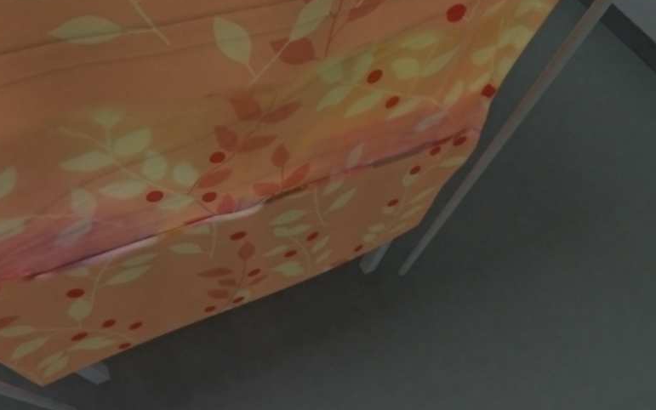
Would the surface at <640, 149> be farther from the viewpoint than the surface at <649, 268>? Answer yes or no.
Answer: yes
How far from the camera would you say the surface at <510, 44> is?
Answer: Somewhere near 0.79 m.
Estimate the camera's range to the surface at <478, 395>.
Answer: About 1.38 m.
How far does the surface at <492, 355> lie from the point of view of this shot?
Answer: 1.46 m, roughly.
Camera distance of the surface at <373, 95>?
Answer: 0.71 m from the camera.
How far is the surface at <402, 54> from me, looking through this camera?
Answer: I'd estimate 0.66 m.
